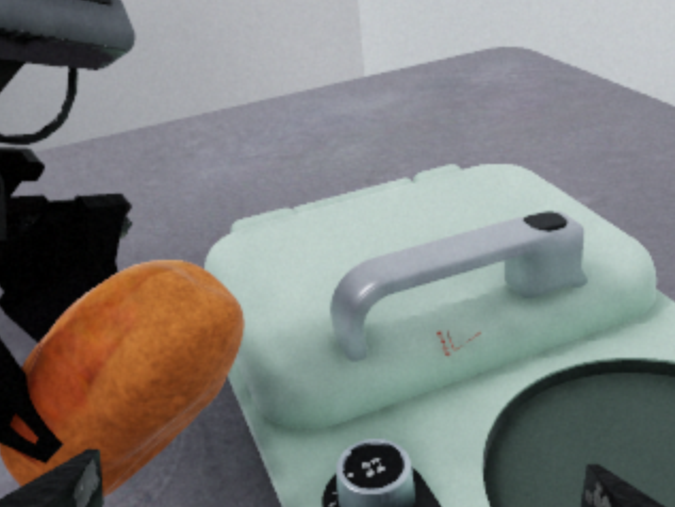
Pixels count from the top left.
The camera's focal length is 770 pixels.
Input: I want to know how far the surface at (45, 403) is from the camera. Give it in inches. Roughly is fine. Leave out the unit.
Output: 9
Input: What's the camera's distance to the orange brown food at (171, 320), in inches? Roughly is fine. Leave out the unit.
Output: 9
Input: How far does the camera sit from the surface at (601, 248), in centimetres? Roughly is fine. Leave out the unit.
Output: 43
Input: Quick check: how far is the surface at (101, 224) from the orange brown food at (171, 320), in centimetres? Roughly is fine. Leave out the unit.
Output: 9
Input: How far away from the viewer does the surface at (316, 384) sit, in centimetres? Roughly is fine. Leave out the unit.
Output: 37
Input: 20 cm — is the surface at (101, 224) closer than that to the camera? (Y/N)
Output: N
